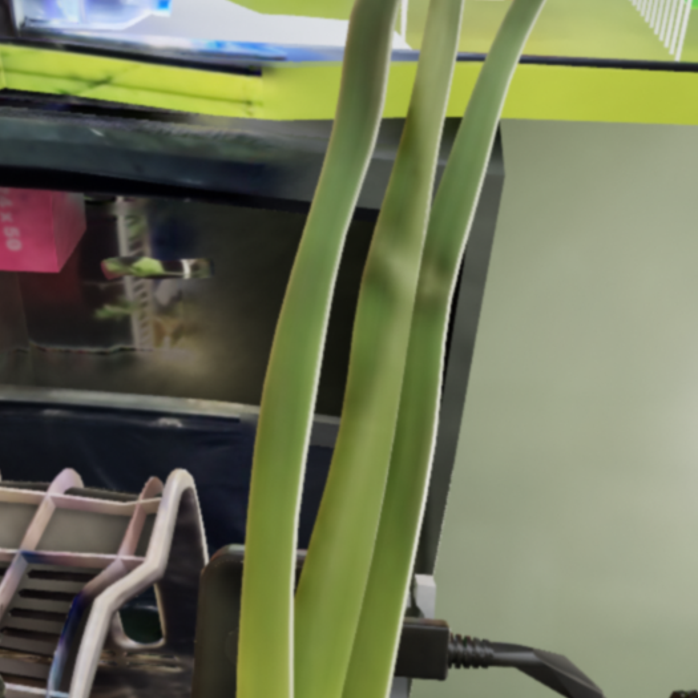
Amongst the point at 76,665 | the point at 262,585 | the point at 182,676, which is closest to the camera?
the point at 262,585

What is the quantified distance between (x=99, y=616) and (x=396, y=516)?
46.8cm

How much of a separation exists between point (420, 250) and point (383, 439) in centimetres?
3.4

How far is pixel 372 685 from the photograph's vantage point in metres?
0.16

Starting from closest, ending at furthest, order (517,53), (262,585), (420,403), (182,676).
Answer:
(262,585) → (420,403) → (517,53) → (182,676)

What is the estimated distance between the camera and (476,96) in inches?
7.51

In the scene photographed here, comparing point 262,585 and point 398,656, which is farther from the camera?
point 398,656

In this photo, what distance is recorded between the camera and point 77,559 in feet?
2.05

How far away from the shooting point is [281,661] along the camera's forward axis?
0.486 feet

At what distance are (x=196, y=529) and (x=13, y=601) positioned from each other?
0.15 meters

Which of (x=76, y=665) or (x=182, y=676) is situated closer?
(x=76, y=665)

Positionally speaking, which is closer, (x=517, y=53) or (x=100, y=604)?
(x=517, y=53)

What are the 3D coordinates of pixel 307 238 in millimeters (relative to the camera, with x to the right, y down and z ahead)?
(-7, -18, 166)

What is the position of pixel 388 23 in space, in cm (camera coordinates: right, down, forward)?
(0.7, -5.9, 18.1)

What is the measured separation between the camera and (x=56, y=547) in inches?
25.28

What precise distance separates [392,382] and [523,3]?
0.266ft

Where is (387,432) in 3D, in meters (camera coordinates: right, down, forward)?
(0.006, 0.014, 0.168)

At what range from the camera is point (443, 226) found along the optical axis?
0.18 meters

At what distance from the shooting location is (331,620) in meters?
0.16

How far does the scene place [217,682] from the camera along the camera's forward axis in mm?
237

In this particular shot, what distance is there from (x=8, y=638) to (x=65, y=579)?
196 mm

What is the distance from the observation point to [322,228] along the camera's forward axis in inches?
6.53
